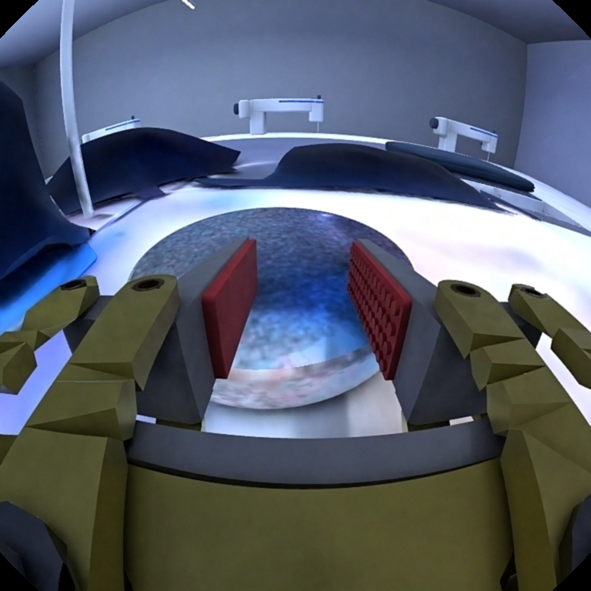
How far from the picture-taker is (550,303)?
0.037 metres

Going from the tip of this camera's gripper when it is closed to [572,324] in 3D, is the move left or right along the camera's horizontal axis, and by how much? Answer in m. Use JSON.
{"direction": "right", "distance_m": 0.046}

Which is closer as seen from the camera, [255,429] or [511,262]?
[255,429]

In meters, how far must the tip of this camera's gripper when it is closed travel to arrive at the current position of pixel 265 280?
0.021

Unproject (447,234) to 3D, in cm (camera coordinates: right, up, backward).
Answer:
(14.5, 5.9, -22.6)

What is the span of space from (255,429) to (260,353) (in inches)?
1.10

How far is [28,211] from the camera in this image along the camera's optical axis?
12.4 cm

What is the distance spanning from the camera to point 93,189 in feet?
1.061

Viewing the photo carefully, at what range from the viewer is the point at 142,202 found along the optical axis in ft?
0.999

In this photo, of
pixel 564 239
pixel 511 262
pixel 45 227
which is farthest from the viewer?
pixel 564 239

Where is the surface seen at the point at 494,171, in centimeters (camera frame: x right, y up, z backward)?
(53.7, 33.4, -53.6)

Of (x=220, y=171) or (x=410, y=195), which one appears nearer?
(x=410, y=195)

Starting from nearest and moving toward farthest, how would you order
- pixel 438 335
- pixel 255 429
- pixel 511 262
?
pixel 438 335 < pixel 255 429 < pixel 511 262

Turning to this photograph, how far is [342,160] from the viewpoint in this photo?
1.241 ft

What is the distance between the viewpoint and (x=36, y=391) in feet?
0.270

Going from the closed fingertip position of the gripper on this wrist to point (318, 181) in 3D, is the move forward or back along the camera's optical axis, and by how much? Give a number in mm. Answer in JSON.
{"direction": "forward", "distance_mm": 220}

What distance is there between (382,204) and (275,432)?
0.271 m

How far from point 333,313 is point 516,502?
0.296ft

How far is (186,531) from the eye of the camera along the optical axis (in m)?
0.012

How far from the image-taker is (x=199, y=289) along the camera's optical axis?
0.171 feet

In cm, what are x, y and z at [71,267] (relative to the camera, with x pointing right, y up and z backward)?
(-18.6, 2.3, -16.9)

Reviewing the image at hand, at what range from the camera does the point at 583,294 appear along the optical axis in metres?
0.153

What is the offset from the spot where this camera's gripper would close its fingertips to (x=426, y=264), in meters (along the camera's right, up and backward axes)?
(0.091, 0.011, -0.072)

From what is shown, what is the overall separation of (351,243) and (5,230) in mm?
238

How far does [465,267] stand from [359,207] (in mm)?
133

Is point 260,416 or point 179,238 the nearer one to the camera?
point 260,416

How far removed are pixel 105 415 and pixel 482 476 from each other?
3.2cm
